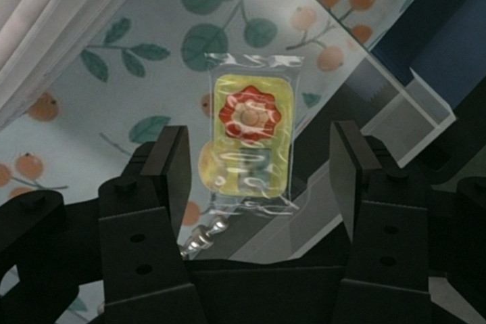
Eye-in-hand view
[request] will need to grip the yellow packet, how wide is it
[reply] 34 mm
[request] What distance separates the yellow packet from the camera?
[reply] 191 mm
